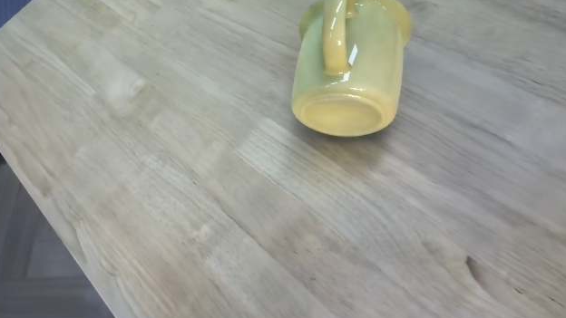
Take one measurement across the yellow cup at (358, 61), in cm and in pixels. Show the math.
Actual size ≈ 8.2 cm
Edges: (300, 51), (402, 70)
Apparent size = sqrt((402 - 300)^2 + (70 - 51)^2) = 104 px
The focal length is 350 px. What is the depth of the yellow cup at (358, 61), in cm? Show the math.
Depth = focal length * actual size / apparent size = 350 * 8.2 / 104 = 27.6 cm
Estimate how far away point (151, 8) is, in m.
0.482
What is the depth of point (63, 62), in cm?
48.6
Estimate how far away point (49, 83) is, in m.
0.476
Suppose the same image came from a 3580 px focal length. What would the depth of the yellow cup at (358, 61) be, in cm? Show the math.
Depth = focal length * actual size / apparent size = 3580 * 8.2 / 104 = 282.3 cm
